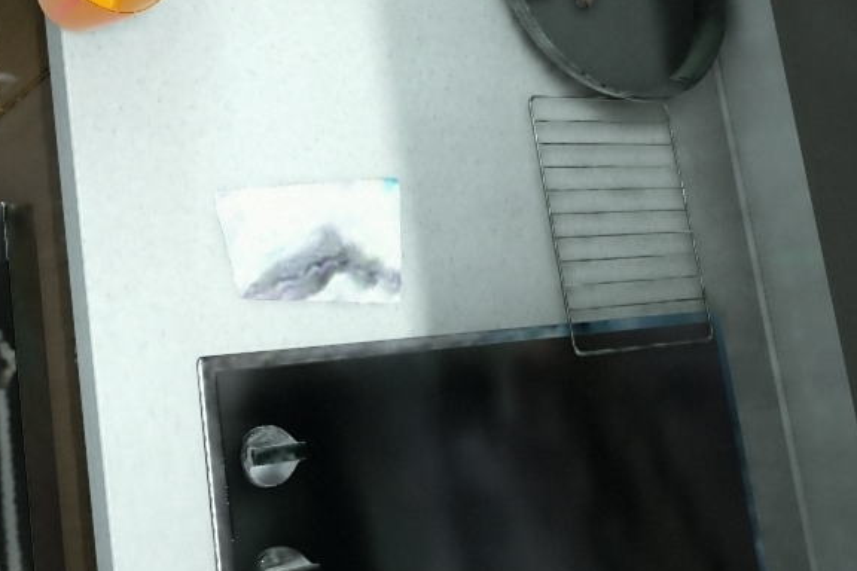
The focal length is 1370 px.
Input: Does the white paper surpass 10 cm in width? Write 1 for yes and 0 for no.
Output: 0
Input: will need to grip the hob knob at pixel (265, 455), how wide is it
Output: 4.0 cm.
